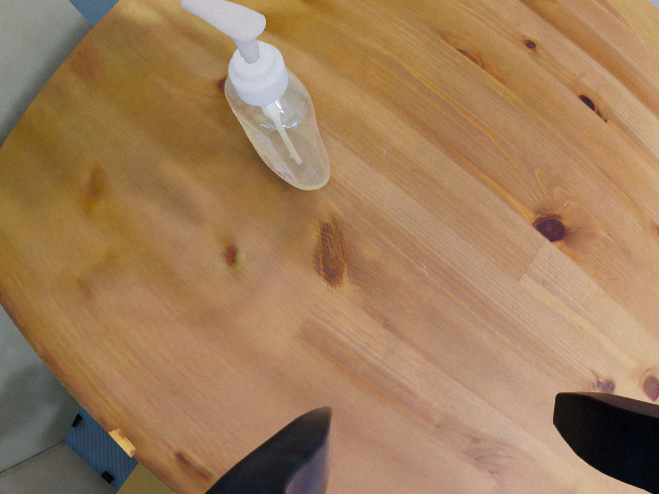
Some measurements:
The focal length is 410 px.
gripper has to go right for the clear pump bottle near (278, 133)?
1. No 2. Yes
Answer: 1.
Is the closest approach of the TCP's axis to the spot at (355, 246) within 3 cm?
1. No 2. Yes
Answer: 1.
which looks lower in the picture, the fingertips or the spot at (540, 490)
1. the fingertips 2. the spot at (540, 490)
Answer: 2.
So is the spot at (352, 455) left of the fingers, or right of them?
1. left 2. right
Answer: 1.
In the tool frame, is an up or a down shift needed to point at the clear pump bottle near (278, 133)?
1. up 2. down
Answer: 1.
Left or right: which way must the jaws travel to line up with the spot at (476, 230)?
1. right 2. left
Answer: 1.
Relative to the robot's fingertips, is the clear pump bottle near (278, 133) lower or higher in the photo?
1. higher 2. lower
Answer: 1.
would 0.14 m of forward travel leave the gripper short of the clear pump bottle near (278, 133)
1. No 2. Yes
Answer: 1.
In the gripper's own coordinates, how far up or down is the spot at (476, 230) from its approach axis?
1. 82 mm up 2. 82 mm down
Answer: 1.
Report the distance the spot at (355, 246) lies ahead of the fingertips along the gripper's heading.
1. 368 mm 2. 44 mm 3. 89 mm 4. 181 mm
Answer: 4.
